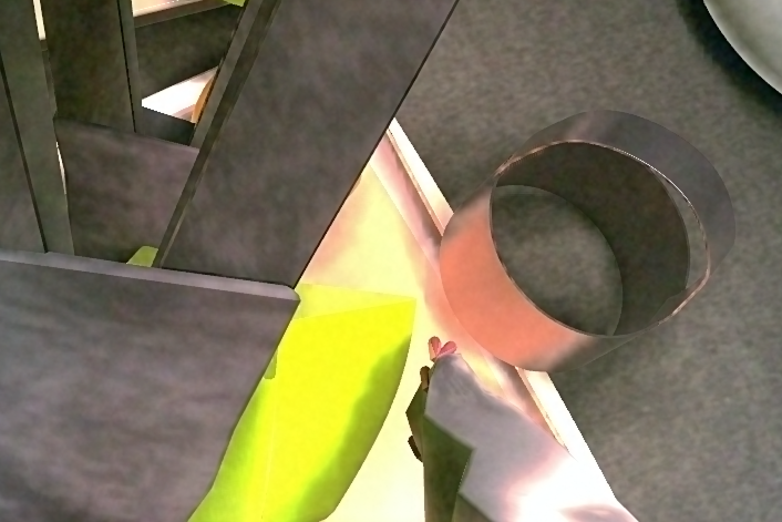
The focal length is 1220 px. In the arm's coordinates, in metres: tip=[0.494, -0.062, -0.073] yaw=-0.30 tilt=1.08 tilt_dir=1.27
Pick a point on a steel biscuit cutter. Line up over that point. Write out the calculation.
Steel biscuit cutter: pixel (629, 211)
Spot straight below the gripper: (146, 398)
Offset right in the image ≈ 0.123 m
Offset up in the image ≈ 0.076 m
Image right, in the arm's axes = (cos(yaw), sin(yaw)) = (cos(-0.30), sin(-0.30)) = (0.955, -0.296)
Image up, in the arm's axes = (-sin(yaw), cos(yaw)) = (0.296, 0.955)
Move = offset right × image right + offset up × image up = 0.123 × (0.955, -0.296) + 0.076 × (0.296, 0.955) = (0.140, 0.036) m
New position = tip + move = (0.494, -0.062) + (0.140, 0.036) = (0.634, -0.026) m
Distance to move = √(0.140² + 0.036²) = 0.145 m
Already lined up (within 0.02 m)? 0.145 ≥ 0.02, so no
